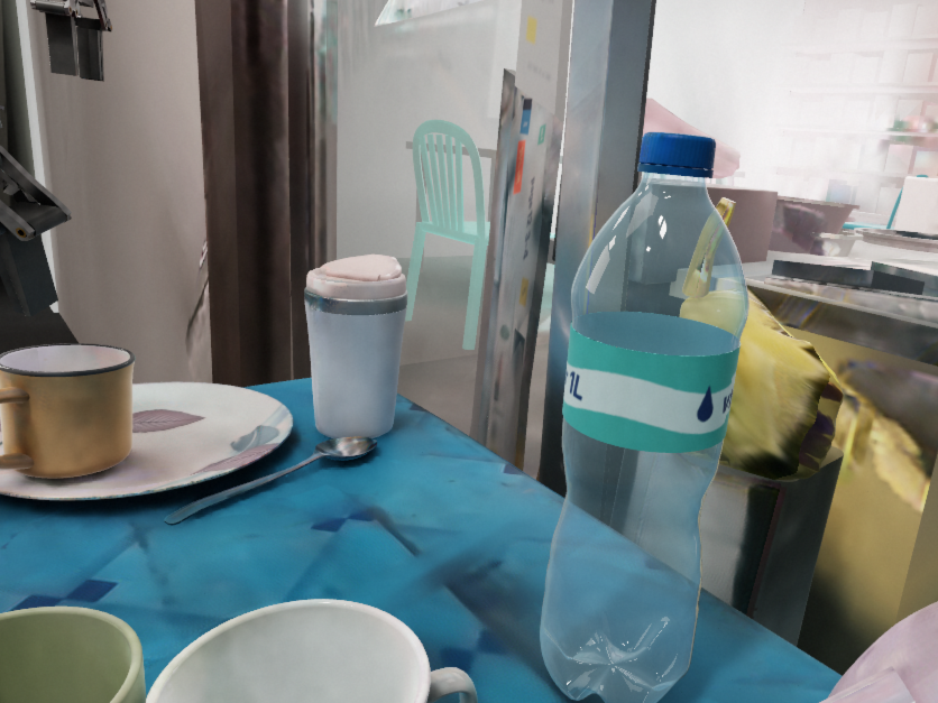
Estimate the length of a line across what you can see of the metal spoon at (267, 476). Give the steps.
Physical size ≈ 16.5 cm
Opposite edges: (178, 509), (371, 438)
Apparent size = √((371 − 178)² + (509 − 438)²) = 206 px
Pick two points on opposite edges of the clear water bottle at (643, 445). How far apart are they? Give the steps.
Physical size ≈ 7.1 cm
Opposite edges: (562, 438), (721, 453)
Apparent size = √((721 − 562)² + (453 − 438)²) = 160 px
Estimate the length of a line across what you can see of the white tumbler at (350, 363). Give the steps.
Physical size ≈ 7.6 cm
Opposite edges: (310, 363), (399, 365)
Apparent size = √((399 − 310)² + (365 − 363)²) = 89 px
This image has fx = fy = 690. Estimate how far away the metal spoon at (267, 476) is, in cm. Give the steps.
Distance = focal length × physical size / apparent size = 690 × 16.5 / 206 = 55.3 cm
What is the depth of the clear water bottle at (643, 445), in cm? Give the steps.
Distance = focal length × physical size / apparent size = 690 × 7.1 / 160 = 30.6 cm
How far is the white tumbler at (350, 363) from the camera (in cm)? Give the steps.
Distance = focal length × physical size / apparent size = 690 × 7.6 / 89 = 58.9 cm
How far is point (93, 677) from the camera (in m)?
0.251
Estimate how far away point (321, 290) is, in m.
0.583
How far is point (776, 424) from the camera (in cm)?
55.0
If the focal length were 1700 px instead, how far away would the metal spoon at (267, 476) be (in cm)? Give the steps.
Distance = focal length × physical size / apparent size = 1700 × 16.5 / 206 = 136.2 cm
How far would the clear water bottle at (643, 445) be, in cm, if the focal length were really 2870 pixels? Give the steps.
Distance = focal length × physical size / apparent size = 2870 × 7.1 / 160 = 127.4 cm
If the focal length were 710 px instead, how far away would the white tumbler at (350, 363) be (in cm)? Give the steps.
Distance = focal length × physical size / apparent size = 710 × 7.6 / 89 = 60.6 cm
